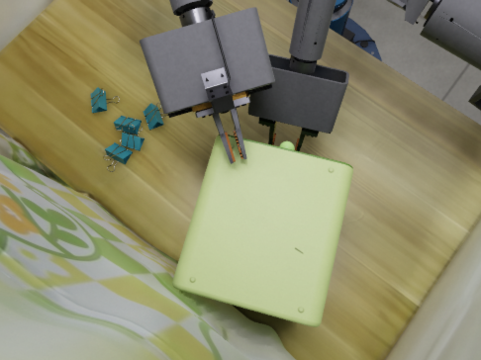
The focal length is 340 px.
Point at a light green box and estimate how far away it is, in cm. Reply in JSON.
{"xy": [258, 211], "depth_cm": 44.1}
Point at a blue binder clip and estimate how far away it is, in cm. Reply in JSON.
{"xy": [116, 148], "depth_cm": 68.6}
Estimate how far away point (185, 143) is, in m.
0.698
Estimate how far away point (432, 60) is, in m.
1.531
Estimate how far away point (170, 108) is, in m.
0.398
